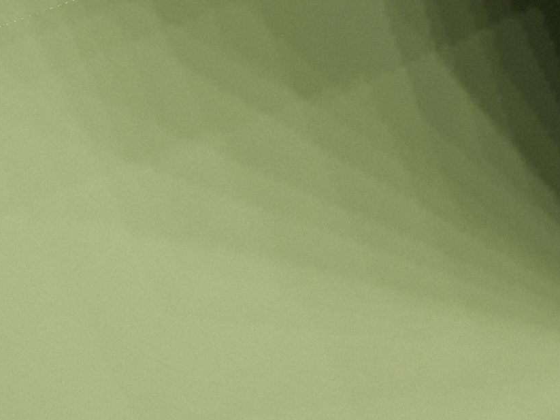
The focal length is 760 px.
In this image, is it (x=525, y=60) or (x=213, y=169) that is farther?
(x=525, y=60)

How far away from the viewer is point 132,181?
1.696m

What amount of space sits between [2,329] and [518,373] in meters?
1.347

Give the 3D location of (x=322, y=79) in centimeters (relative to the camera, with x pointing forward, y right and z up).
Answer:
(177.0, 9.8, 30.3)

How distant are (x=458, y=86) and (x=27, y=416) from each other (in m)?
1.278

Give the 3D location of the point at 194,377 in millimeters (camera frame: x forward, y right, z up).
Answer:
(1835, -205, -400)

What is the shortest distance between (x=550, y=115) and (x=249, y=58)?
819 millimetres

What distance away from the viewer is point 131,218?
1.713m

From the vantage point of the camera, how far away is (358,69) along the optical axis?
5.870 ft

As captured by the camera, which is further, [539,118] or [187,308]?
[539,118]

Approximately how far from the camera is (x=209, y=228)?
5.801ft

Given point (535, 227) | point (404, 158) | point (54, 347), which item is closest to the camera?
point (54, 347)

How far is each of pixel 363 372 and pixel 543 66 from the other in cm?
90.9

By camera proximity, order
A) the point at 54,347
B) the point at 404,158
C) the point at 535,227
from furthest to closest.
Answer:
1. the point at 535,227
2. the point at 404,158
3. the point at 54,347

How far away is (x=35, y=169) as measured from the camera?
1633 mm

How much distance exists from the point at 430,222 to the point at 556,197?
0.373 metres

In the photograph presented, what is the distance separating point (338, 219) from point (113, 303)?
56.4 centimetres

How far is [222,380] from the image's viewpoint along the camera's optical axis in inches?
73.11

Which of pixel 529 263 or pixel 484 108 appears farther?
pixel 529 263

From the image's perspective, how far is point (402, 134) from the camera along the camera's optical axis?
1856 millimetres

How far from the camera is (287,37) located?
1726 millimetres

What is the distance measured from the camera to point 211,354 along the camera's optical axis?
1.835 m

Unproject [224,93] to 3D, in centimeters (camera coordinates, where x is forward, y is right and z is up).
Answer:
(171.2, -12.6, 26.2)
